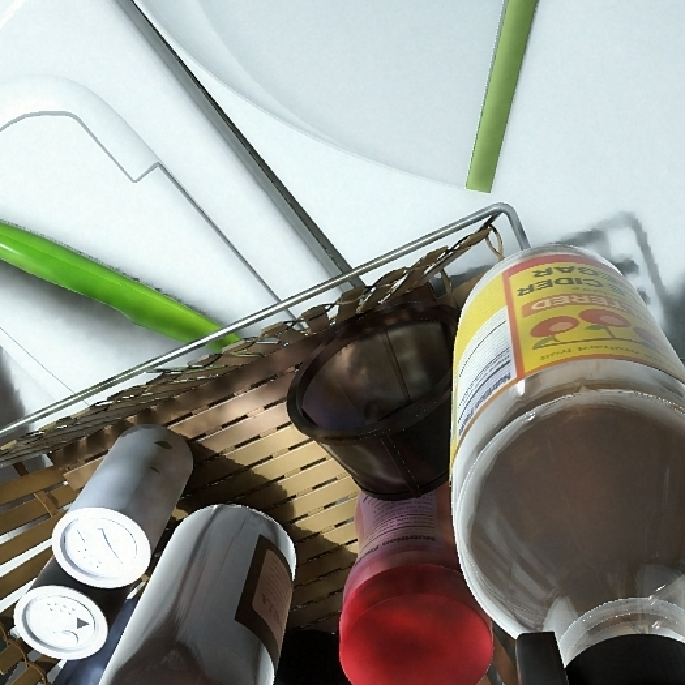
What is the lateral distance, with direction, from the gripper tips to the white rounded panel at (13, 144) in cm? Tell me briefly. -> For the white rounded panel at (13, 144): 23.7 cm to the left.
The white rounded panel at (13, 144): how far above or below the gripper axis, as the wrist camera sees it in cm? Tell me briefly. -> That's 13.8 cm up, gripper frame.
